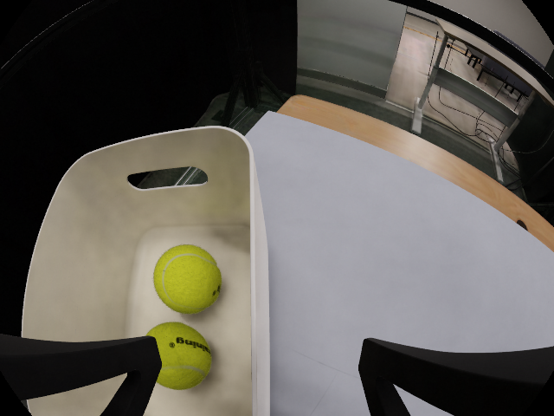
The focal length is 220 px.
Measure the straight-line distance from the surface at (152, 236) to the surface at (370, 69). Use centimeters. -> About 164.4 centimeters apart.
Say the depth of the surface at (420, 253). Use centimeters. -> Depth: 22.6 centimeters.
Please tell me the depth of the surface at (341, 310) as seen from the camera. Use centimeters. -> 20.6 centimeters from the camera.
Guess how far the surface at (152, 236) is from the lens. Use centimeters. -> Around 24.9 centimeters.
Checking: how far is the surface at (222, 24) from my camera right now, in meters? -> The depth is 0.955 meters.
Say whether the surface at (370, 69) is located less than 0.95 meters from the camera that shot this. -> No.
